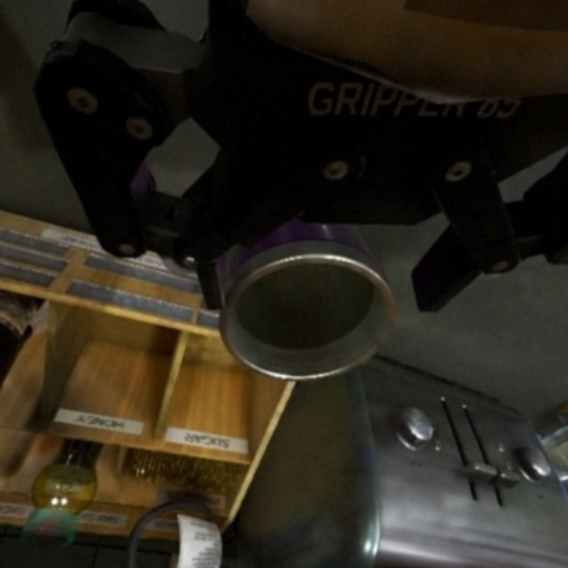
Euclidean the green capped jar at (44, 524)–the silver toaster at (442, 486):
13.0 inches
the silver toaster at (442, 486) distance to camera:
12.1 inches
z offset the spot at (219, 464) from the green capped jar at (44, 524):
3.1 inches
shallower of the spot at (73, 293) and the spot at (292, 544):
The spot at (73, 293)
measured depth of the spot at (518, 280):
14.3 inches
